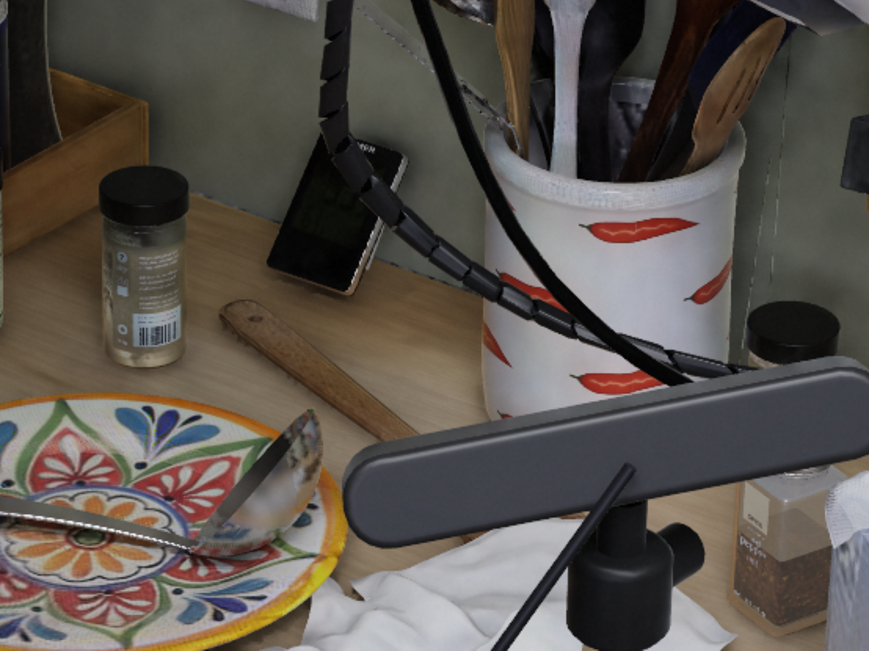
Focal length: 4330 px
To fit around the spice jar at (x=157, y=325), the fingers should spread five centimetres.
